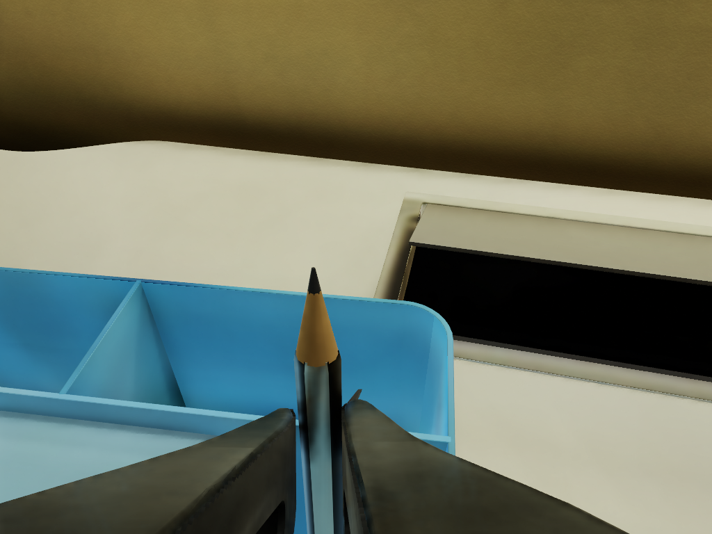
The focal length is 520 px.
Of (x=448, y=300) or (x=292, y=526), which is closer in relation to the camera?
(x=292, y=526)

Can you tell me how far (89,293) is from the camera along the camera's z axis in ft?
0.55

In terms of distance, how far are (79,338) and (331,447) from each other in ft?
0.43

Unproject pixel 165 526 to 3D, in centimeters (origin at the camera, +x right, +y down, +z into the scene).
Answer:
(-1.3, 1.7, 3.4)

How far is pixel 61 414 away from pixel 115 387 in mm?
20

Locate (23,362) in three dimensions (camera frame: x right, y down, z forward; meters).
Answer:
(-0.127, 0.036, 0.198)

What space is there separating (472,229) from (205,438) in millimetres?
216

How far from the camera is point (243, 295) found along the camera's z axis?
0.521 feet

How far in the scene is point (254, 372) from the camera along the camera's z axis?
183 millimetres

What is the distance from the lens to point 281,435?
73 millimetres

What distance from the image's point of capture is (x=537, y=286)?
16.69 inches

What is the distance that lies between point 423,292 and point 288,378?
0.943 ft

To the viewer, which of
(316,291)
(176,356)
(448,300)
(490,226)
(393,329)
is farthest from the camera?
(448,300)

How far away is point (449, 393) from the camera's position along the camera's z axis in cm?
12.8

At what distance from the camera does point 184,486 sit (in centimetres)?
4.4

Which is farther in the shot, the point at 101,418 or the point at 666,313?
the point at 666,313

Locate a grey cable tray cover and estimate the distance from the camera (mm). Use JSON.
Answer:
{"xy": [599, 248], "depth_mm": 284}

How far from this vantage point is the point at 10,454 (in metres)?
0.13
